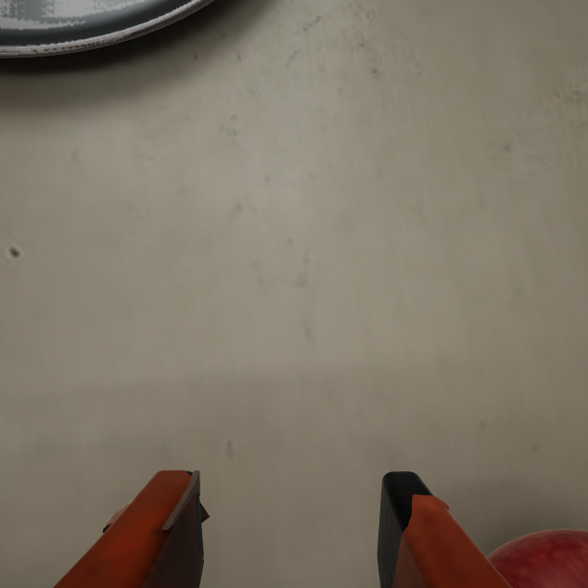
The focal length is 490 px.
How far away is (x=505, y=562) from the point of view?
142 mm

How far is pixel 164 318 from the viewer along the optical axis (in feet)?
0.598

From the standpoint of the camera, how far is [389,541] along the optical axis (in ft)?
0.268

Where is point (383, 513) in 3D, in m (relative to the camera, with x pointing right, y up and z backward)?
(0.016, -0.040, -0.088)

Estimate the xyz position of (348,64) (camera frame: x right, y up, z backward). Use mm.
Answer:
(24, 101, -214)

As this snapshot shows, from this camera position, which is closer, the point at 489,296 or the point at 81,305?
the point at 81,305

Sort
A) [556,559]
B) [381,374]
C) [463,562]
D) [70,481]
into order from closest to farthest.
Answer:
[463,562]
[556,559]
[70,481]
[381,374]

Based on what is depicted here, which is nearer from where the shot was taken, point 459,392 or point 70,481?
point 70,481

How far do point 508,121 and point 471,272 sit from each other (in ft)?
0.246

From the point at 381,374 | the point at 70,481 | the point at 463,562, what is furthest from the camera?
the point at 381,374

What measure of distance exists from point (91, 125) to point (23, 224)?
0.047 metres

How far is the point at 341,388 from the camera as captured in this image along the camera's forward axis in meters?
0.187

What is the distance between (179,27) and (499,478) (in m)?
0.226

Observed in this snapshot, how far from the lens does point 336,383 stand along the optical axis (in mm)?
187

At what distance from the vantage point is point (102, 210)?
186mm

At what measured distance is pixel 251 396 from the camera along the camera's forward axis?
182 millimetres

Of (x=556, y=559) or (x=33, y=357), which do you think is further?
(x=33, y=357)

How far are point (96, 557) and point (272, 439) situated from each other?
0.117m

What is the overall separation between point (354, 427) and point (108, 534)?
0.414 ft

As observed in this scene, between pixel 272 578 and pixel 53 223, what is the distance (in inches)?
5.97

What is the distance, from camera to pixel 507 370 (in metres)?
0.198

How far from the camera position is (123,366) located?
177 millimetres

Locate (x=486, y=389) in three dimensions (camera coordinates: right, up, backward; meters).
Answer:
(0.078, -0.038, -0.195)
